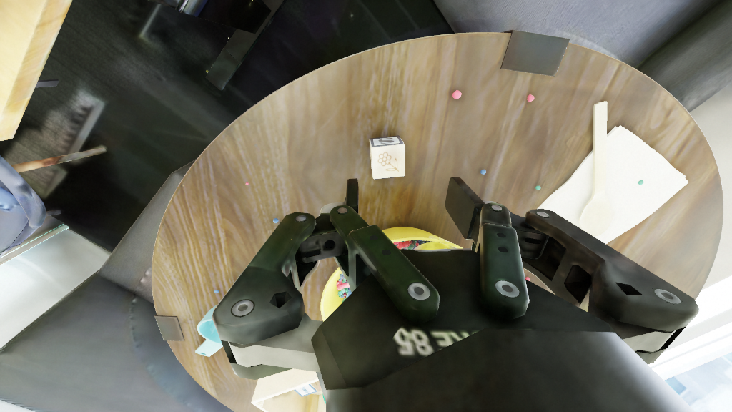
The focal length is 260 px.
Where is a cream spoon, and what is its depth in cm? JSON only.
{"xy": [603, 217], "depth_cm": 29.7}
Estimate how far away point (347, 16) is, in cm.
105.9
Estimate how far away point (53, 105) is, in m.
1.158
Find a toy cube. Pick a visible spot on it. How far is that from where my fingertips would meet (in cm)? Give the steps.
Where the fingertips would meet: at (401, 190), depth ≈ 17.1 cm
Toy cube: at (384, 155), depth ≈ 23.0 cm
Forward = object depth − fingertip depth = 23.0 − 17.1 = 5.9 cm
Right of the fingertips ≈ -0.6 cm
Down from the fingertips ≈ -3.4 cm
Distance = √(forward² + right² + down²) = √(5.9² + (-0.6)² + (-3.4)²) = 6.8 cm
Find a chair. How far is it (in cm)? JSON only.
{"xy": [30, 207], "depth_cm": 87.8}
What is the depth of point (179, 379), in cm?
113.0
